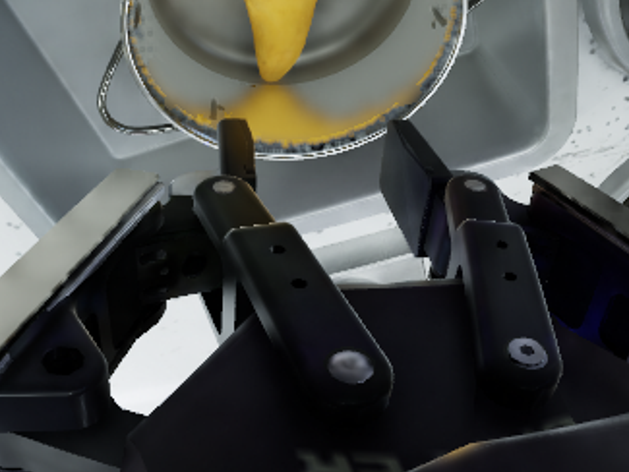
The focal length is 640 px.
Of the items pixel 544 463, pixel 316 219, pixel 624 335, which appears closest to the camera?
pixel 544 463

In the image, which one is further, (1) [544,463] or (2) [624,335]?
(2) [624,335]

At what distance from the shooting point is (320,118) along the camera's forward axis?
0.280 meters

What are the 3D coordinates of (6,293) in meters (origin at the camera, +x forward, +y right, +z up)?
(0.085, -0.044, -0.009)

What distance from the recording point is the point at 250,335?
93mm

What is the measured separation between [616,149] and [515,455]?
0.935ft

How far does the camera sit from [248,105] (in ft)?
0.922

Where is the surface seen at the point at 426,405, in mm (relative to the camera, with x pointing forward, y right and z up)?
(83, 16, -23)

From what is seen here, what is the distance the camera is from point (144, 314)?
12.3 cm

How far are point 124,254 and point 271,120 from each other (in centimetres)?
17.7

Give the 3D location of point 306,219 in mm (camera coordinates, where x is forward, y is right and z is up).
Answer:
(292, -4, 8)

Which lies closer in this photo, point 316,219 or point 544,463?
point 544,463

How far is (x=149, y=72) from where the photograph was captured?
236 millimetres

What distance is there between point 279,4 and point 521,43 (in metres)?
0.105

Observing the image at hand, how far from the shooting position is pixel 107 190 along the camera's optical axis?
0.112 meters

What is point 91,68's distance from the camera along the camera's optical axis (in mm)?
289

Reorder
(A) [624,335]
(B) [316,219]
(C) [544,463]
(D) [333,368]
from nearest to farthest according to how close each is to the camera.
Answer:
1. (C) [544,463]
2. (D) [333,368]
3. (A) [624,335]
4. (B) [316,219]

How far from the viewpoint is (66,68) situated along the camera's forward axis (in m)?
0.286

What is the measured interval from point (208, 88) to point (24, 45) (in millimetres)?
90

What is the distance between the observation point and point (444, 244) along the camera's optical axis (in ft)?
0.456

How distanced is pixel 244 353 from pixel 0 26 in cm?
23.0

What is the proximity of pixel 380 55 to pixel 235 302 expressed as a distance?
204mm
